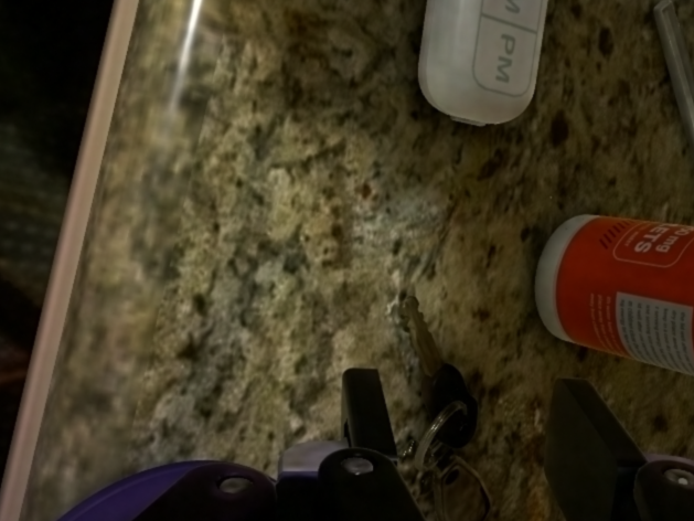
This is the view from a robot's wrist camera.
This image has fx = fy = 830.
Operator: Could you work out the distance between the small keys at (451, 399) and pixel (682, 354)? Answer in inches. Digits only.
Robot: 3.0
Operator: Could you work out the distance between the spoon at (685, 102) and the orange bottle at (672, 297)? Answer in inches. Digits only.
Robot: 4.7
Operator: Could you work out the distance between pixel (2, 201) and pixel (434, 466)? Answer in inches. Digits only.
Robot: 38.5
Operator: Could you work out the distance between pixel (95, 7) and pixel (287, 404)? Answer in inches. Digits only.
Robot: 40.9
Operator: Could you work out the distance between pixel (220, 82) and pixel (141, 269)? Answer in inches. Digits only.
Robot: 2.2
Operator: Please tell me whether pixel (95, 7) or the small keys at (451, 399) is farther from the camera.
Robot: pixel (95, 7)
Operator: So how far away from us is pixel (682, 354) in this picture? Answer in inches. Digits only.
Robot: 10.6
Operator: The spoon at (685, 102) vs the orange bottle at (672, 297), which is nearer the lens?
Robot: orange bottle
